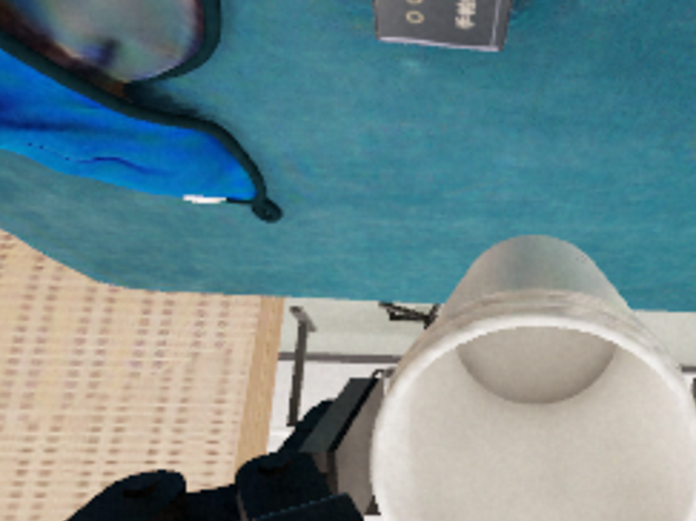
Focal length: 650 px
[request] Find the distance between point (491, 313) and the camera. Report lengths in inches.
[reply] That's 5.0 in.
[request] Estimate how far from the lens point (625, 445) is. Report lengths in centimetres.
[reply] Maybe 16.2 cm.
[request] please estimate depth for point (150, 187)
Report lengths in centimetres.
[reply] Point (150, 187) sits about 45.6 cm away.
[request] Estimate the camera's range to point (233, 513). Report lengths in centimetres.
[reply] Close to 11.0 cm.
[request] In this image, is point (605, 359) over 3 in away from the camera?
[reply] Yes.
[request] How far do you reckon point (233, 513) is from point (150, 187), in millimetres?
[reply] Straight line: 369 mm.
